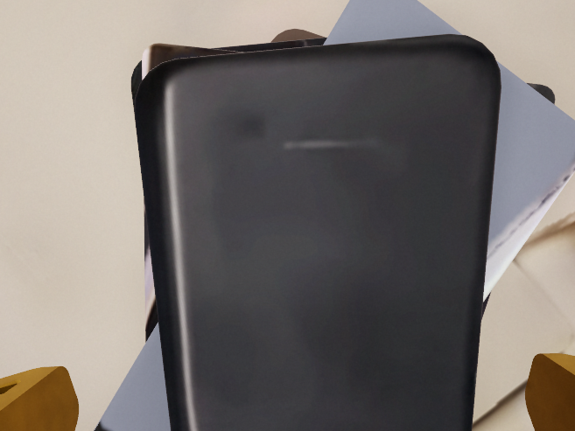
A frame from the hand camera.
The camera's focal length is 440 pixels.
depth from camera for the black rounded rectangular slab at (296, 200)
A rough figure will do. Measured from the camera, the black rounded rectangular slab at (296, 200) is 9 cm away.
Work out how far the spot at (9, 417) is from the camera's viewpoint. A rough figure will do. From where the picture was taken, the spot at (9, 417) is about 7 cm away.
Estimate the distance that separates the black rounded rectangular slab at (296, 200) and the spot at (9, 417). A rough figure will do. The segment joining the black rounded rectangular slab at (296, 200) and the spot at (9, 417) has a length of 6 cm.
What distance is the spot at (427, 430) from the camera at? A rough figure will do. Looking through the camera, the spot at (427, 430) is about 10 cm away.
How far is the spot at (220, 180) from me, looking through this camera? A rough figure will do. The spot at (220, 180) lies at roughly 9 cm from the camera.
